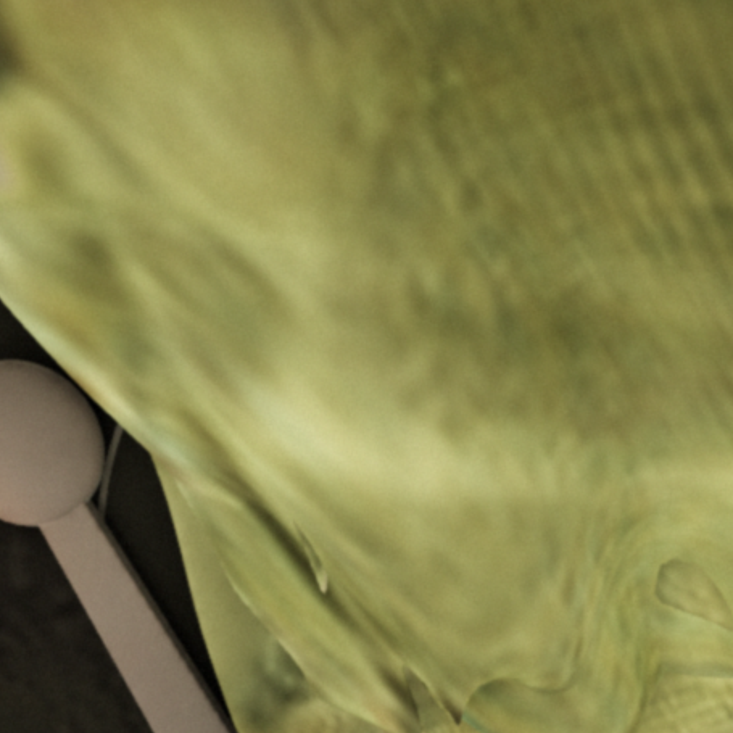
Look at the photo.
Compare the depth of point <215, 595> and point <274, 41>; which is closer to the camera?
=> point <274, 41>
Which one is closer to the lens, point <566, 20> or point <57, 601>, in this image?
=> point <566, 20>
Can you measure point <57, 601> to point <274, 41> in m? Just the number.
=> 0.093
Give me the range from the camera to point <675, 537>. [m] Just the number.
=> 0.153
